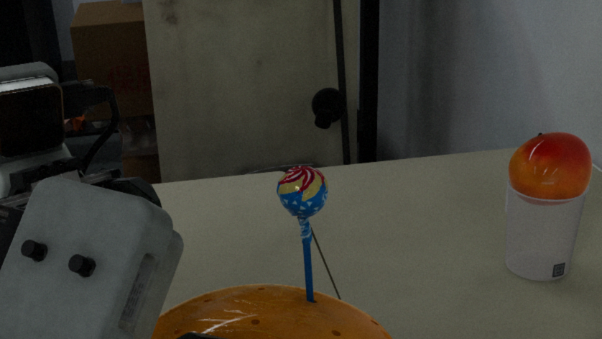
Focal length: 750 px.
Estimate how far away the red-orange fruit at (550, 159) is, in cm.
75.0
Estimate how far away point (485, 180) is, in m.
1.006
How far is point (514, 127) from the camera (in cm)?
129.5
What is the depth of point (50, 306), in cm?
22.1
